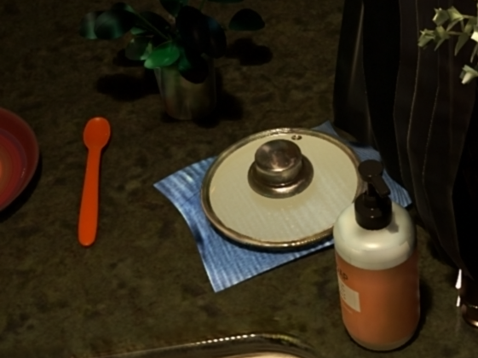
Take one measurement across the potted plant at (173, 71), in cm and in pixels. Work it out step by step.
True size ≈ 10.6 cm
Opposite edges: (162, 17), (183, 120)
Apparent size = sqrt((183 - 162)^2 + (120 - 17)^2) = 105 px
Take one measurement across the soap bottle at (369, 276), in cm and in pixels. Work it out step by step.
True size ≈ 6.4 cm
Opposite edges: (338, 278), (418, 273)
Apparent size = sqrt((418 - 338)^2 + (278 - 273)^2) = 80 px
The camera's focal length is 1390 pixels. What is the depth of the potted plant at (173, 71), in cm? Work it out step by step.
Depth = focal length * true size / apparent size = 1390 * 10.6 / 105 = 140.3 cm
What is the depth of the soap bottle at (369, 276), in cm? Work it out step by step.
Depth = focal length * true size / apparent size = 1390 * 6.4 / 80 = 111.2 cm
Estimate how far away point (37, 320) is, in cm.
120.8
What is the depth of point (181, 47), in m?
1.303
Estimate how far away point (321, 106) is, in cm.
138.8
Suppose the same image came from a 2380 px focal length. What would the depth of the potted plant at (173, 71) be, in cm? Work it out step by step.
Depth = focal length * true size / apparent size = 2380 * 10.6 / 105 = 240.3 cm
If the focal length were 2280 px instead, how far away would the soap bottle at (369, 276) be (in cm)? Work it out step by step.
Depth = focal length * true size / apparent size = 2280 * 6.4 / 80 = 182.4 cm
